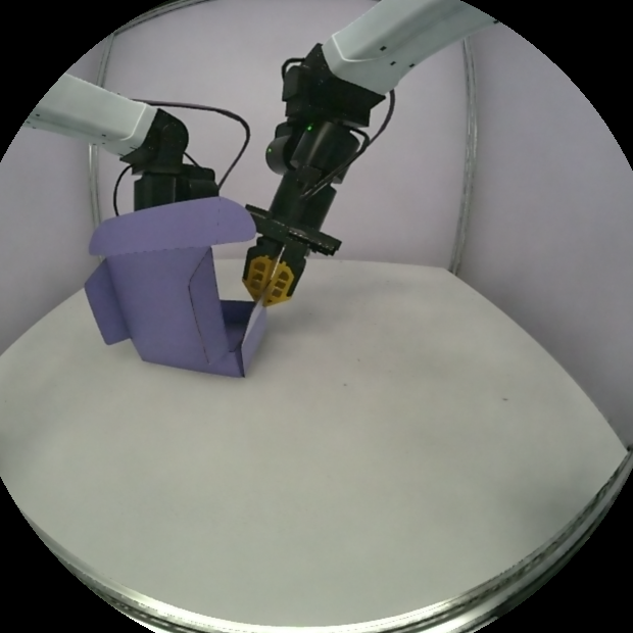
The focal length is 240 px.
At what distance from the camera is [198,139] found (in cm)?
48.4

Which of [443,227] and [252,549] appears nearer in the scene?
[252,549]

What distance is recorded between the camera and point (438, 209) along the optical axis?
62.9 cm

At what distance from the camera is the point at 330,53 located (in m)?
0.114

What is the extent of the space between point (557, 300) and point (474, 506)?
47.7 cm

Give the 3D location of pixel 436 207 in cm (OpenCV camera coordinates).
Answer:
(36.6, -33.3, 62.6)

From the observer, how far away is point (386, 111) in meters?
0.481

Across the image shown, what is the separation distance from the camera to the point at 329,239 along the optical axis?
8.25 inches

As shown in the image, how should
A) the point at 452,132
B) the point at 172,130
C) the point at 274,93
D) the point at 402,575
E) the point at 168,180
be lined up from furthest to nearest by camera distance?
1. the point at 452,132
2. the point at 274,93
3. the point at 168,180
4. the point at 172,130
5. the point at 402,575

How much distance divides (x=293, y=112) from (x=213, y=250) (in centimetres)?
56.0

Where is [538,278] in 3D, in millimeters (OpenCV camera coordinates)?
(507, -89, 383)

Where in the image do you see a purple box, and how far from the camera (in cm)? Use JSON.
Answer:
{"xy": [179, 315], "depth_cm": 20.6}

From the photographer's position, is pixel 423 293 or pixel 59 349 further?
pixel 423 293

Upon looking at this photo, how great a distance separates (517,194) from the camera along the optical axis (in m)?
0.406

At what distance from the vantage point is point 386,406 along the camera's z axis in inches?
8.80

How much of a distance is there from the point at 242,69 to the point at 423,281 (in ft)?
2.510

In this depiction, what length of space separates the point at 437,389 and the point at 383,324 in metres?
0.146

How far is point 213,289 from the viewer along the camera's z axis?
7.23 inches
